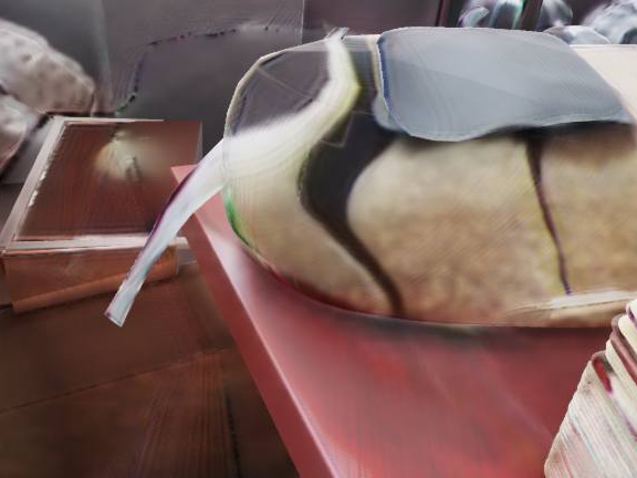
camera-nearest of the spot at pixel (216, 89) and the spot at pixel (490, 366) - The spot at pixel (490, 366).
depth reading for the spot at pixel (250, 299) - 0.45 metres.
the spot at pixel (8, 203) depth - 1.25 metres.
